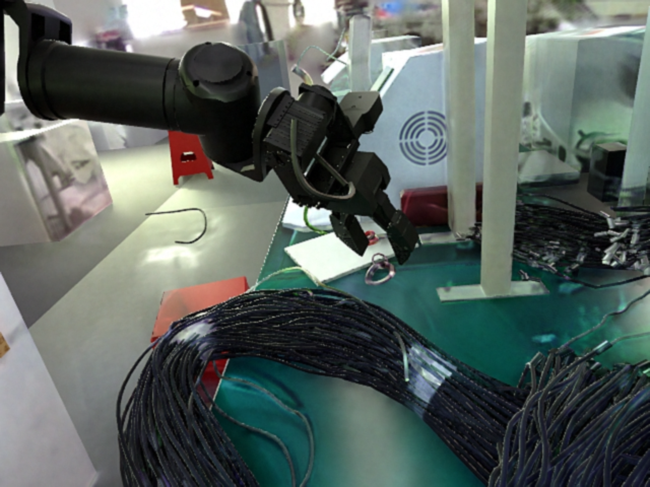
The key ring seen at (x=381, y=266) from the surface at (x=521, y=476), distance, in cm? 43.3
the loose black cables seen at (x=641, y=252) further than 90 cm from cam No
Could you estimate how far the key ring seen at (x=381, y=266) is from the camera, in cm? 68.8
